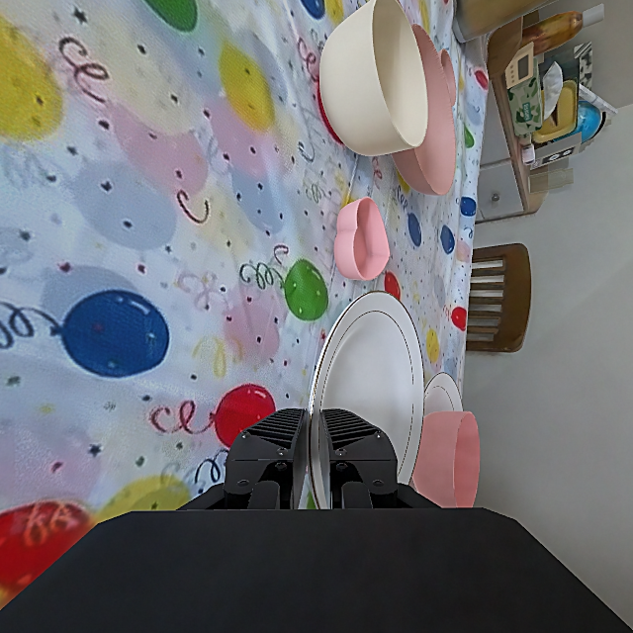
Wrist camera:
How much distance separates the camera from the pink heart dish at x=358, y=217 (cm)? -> 32.4 centimetres
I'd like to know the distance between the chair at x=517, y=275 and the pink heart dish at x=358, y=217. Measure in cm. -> 103.8 centimetres
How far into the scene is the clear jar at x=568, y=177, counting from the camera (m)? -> 1.157 metres
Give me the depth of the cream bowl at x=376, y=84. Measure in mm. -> 244 millimetres
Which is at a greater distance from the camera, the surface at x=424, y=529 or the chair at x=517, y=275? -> the chair at x=517, y=275
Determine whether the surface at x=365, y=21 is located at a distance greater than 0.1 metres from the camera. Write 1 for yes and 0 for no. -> 1
